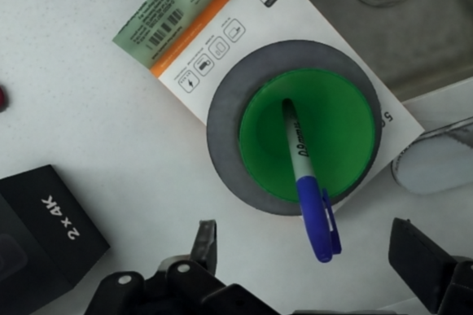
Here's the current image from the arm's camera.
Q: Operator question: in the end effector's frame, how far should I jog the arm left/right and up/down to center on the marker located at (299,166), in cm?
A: right by 0.6; up by 2.4
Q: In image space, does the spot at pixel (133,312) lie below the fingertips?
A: yes
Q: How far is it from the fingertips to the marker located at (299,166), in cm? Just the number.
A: 4.2
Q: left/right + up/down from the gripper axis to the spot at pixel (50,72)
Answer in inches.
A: left by 8.1; up by 3.2
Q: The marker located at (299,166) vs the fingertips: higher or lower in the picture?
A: higher
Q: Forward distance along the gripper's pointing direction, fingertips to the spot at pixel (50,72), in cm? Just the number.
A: 15.2
